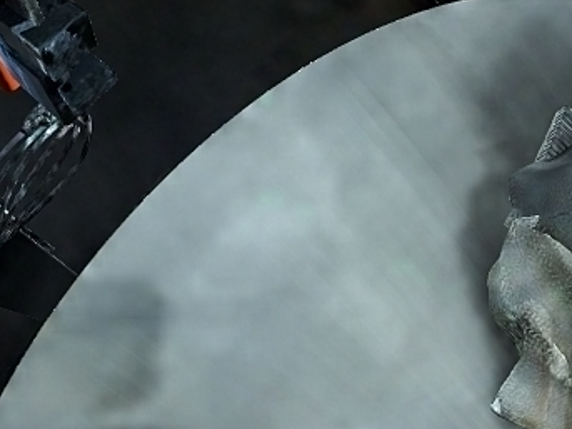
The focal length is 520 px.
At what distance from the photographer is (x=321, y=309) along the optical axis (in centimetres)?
20.3

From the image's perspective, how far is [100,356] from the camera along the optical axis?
184mm

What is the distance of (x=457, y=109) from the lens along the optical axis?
242 mm

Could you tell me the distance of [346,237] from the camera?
0.21m

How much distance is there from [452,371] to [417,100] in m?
0.12

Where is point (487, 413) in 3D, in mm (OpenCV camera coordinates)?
(90, 81, 202)

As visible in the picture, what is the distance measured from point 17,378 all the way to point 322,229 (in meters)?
0.14

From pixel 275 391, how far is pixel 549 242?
0.12 meters

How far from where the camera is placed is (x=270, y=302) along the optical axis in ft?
0.66

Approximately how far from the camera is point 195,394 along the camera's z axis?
18.5cm

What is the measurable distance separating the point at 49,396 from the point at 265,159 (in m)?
0.13

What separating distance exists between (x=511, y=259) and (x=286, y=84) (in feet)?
0.40

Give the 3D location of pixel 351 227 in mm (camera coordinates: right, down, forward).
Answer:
(27, 5, 215)

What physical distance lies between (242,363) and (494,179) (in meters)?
0.14

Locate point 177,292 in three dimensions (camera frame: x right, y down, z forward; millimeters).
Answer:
(-42, 30, 196)

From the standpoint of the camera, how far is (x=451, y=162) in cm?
23.2

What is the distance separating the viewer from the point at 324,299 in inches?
8.03

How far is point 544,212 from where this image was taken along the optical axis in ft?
0.61
